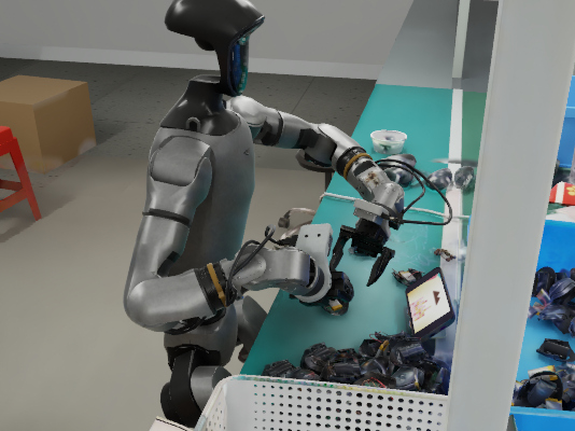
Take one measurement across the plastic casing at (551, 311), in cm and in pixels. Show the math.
Physical size ≈ 5.2 cm
Opposite edges: (539, 312), (569, 311)
Size in the image = sqrt((569 - 539)^2 + (312 - 311)^2) = 30 px
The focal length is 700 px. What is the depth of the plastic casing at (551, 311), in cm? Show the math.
Depth = focal length * physical size / size in the image = 700 * 5.2 / 30 = 121.3 cm
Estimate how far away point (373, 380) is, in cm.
102.4
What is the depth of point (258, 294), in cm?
272.4
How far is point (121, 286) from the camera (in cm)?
274.9
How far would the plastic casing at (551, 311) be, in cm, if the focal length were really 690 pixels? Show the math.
Depth = focal length * physical size / size in the image = 690 * 5.2 / 30 = 119.6 cm
